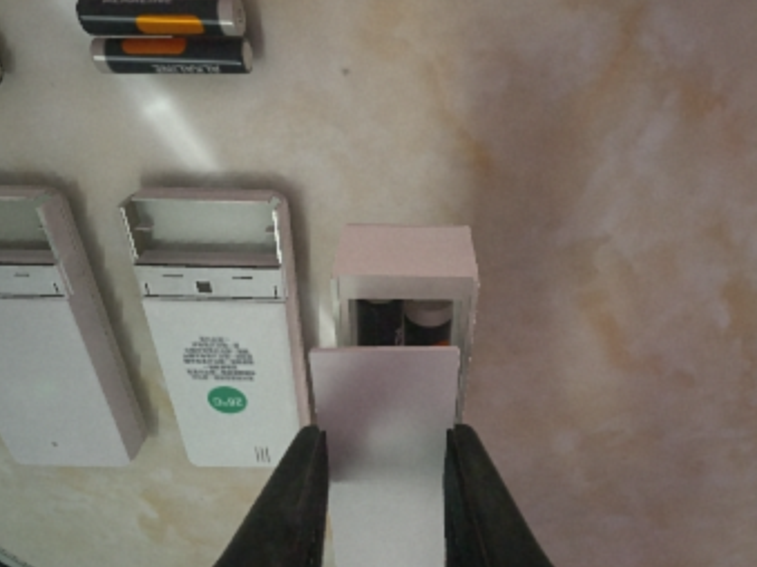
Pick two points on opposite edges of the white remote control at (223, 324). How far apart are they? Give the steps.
Real size ≈ 5.3 cm
Endpoints: (152, 332), (298, 317)
Apparent size = √((298 - 152)² + (332 - 317)²) = 147 px
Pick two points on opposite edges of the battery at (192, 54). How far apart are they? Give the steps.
Real size ≈ 4.4 cm
Endpoints: (92, 54), (252, 54)
Apparent size = 252 - 92 = 160 px
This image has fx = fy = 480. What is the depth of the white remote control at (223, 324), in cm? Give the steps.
Distance = focal length × real size / apparent size = 480 × 5.3 / 147 = 17.3 cm
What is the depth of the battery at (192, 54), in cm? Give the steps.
Distance = focal length × real size / apparent size = 480 × 4.4 / 160 = 13.2 cm
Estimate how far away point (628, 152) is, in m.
0.164
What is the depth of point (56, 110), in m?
0.156
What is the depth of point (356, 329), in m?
0.104
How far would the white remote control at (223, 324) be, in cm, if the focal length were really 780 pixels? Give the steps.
Distance = focal length × real size / apparent size = 780 × 5.3 / 147 = 28.1 cm
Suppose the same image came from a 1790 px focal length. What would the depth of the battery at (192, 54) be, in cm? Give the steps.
Distance = focal length × real size / apparent size = 1790 × 4.4 / 160 = 49.2 cm
